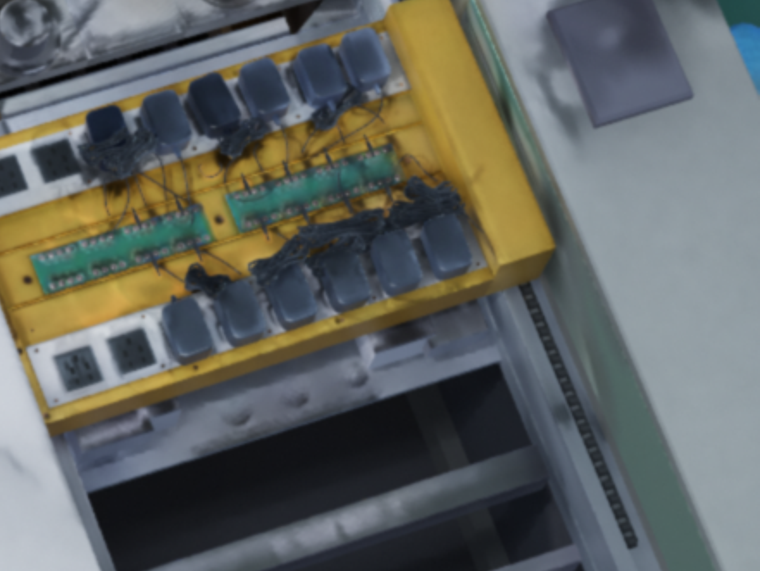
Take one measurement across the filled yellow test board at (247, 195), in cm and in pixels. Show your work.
Real span ≈ 30.4 cm
Edges: (206, 72), (301, 355)
Apparent span = √((301 − 206)² + (355 − 72)²) = 299 px
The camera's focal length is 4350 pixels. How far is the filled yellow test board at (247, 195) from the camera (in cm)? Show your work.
Depth = focal length × real span ÷ apparent span = 4350 × 30.4 ÷ 299 = 442.3 cm
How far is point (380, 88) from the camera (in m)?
4.473
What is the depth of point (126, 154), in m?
4.386
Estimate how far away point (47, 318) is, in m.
4.364
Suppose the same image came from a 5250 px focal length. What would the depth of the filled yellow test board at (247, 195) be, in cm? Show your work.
Depth = focal length × real span ÷ apparent span = 5250 × 30.4 ÷ 299 = 533.8 cm
